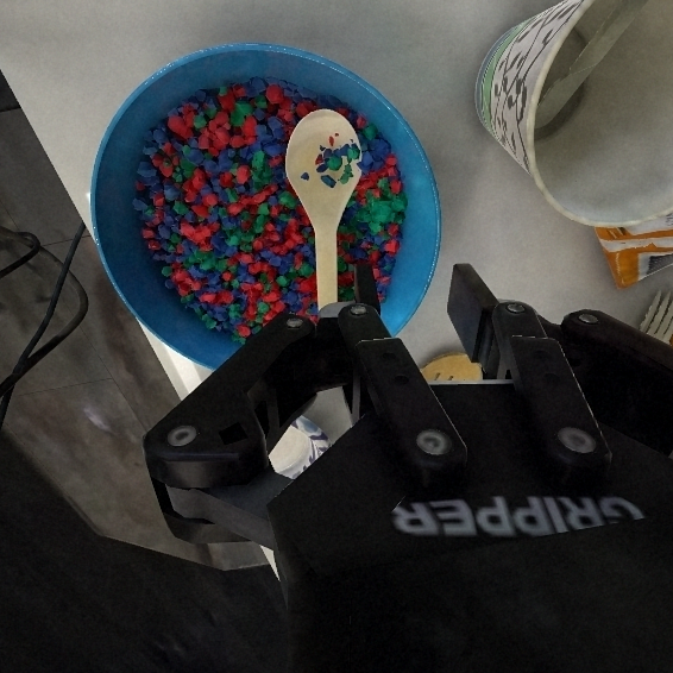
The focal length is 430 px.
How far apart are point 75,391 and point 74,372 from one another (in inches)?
3.31

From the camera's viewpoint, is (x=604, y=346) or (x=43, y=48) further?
(x=43, y=48)

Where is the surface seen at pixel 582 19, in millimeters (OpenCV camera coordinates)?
(121, -156, 214)

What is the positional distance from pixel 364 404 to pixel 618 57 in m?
0.228

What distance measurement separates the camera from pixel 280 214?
245 millimetres

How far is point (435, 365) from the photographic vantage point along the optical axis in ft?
1.117

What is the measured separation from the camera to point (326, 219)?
23.5 centimetres

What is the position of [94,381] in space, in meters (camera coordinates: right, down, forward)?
(-0.805, 0.149, 1.433)

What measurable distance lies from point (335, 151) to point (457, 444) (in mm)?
184

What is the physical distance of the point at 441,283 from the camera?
31.2cm

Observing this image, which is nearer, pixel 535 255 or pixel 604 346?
pixel 604 346

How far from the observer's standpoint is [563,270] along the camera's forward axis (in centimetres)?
31.0

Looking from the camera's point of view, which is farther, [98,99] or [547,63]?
[98,99]

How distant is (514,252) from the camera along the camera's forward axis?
0.301 m

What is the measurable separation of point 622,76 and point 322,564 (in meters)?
0.264

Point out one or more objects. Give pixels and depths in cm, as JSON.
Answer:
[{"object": "beige fork", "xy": [660, 313], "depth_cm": 32.0}, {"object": "blue bowl", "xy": [138, 272], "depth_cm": 24.3}, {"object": "utensil", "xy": [551, 99], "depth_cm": 20.8}]

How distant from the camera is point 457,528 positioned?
0.068 meters

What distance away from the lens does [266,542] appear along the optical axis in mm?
81
